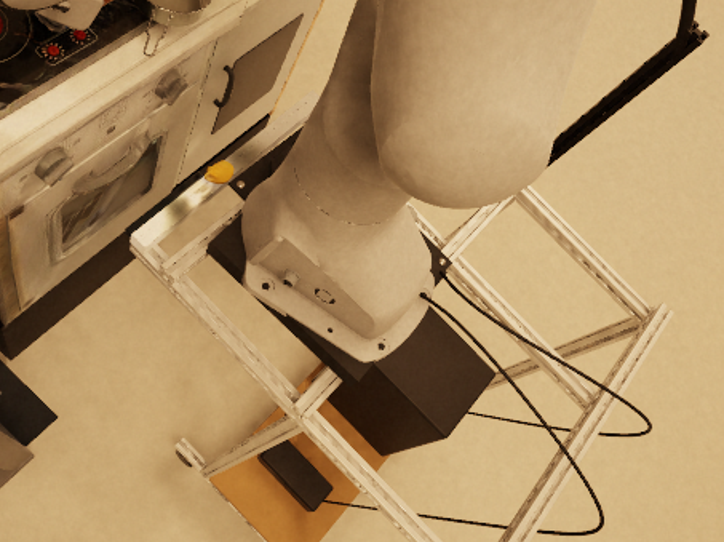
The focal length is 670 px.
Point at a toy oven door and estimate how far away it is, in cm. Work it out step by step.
Position in the image: (48, 253)
Edge pixels: (9, 266), (189, 124)
Size in the image = √((189 − 9)² + (266 − 124)²) = 229 px
Real size ≈ 32.6 cm
Distance from the camera = focal length × real size ÷ size in the image = 670 × 32.6 ÷ 229 = 95.4 cm
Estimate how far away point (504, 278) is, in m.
1.675
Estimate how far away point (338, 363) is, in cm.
66.9
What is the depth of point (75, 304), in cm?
129.9
